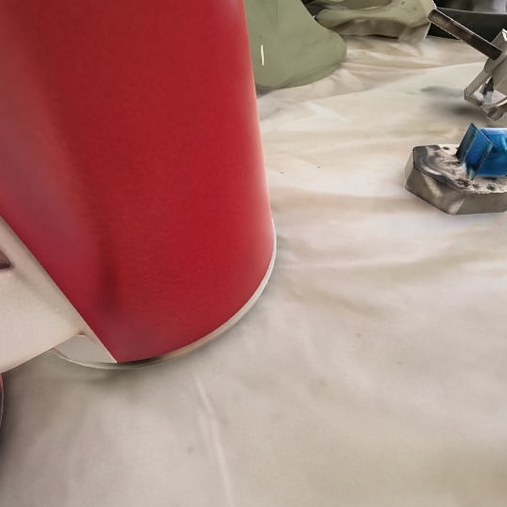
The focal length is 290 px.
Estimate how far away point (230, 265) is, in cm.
13.7
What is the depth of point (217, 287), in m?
0.138
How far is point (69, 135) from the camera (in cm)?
7.1
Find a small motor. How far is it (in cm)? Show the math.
Position in the image: (449, 174)
Edge pixels: (472, 122), (472, 214)
Size in pixels = 214 - 122 = 92 px
Real size ≈ 6.5 cm
Depth = focal length · real size / size in pixels = 290 · 6.5 / 92 = 20.5 cm
